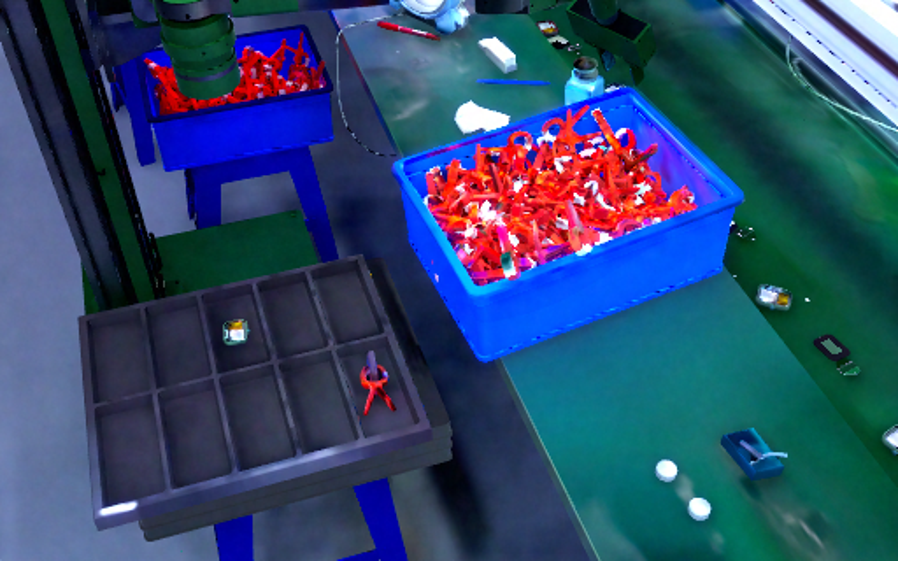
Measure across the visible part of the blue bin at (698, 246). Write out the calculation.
Real size ≈ 44.3 cm
Edge pixels: (424, 268), (709, 159)
Size in pixels = √((709 − 424)² + (268 − 159)²) = 305 px
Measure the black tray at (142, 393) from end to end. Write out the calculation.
Real size ≈ 49.3 cm
Edge pixels: (86, 424), (396, 340)
Size in pixels = √((396 − 86)² + (424 − 340)²) = 321 px
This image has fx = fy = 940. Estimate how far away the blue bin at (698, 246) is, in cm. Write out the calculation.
Distance = focal length × real size / size in pixels = 940 × 44.3 / 305 = 136.5 cm
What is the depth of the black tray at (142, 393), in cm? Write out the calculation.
Distance = focal length × real size / size in pixels = 940 × 49.3 / 321 = 144.4 cm
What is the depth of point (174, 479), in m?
1.370
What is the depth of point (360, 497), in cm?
160.9
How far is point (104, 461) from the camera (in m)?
1.391
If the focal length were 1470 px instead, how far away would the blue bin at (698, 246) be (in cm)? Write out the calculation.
Distance = focal length × real size / size in pixels = 1470 × 44.3 / 305 = 213.5 cm
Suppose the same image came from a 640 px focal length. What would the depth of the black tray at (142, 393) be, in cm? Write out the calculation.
Distance = focal length × real size / size in pixels = 640 × 49.3 / 321 = 98.3 cm
